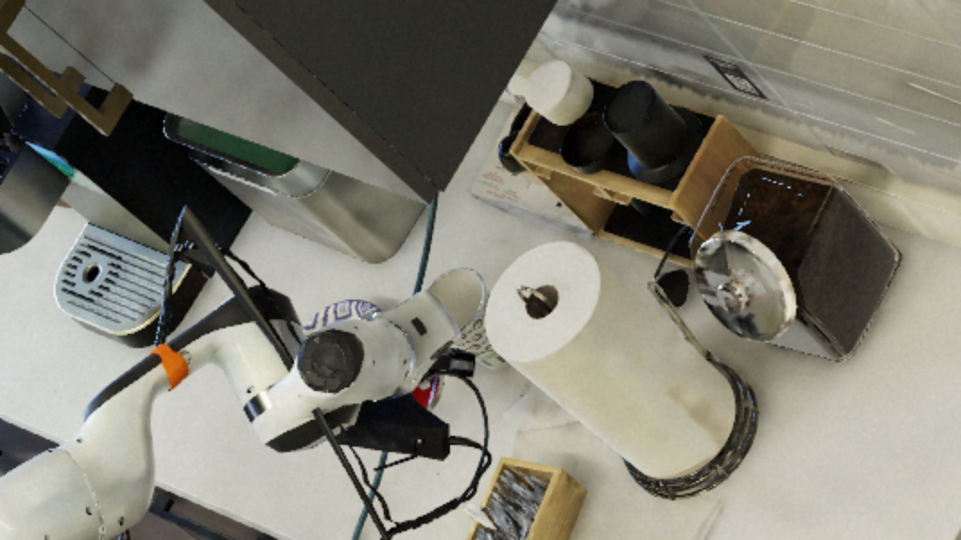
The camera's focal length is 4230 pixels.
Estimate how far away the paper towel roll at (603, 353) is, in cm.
478.9
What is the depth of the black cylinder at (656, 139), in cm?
464.1
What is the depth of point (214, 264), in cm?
449.1
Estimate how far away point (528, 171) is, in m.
4.80
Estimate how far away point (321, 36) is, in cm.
402.0
